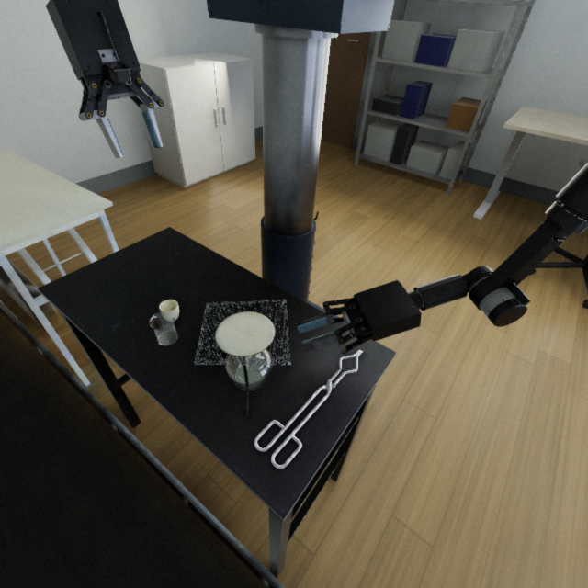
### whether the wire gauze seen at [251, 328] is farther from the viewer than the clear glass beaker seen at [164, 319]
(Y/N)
N

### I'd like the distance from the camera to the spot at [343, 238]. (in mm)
2451mm

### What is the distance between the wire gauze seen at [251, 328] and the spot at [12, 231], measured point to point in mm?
947mm

